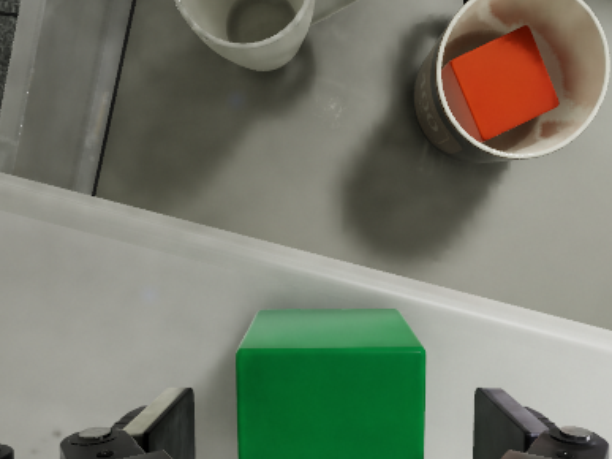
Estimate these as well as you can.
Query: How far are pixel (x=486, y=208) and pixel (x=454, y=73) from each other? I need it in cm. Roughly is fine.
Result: Close to 11 cm.
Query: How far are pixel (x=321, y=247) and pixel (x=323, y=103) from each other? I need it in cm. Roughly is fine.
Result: Close to 10 cm.
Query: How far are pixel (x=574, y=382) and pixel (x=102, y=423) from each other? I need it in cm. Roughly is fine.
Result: Close to 17 cm.
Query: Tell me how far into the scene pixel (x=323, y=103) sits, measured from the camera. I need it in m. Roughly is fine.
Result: Roughly 0.38 m.
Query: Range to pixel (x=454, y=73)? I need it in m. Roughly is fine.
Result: Approximately 0.31 m.
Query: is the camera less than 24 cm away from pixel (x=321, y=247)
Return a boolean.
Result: false
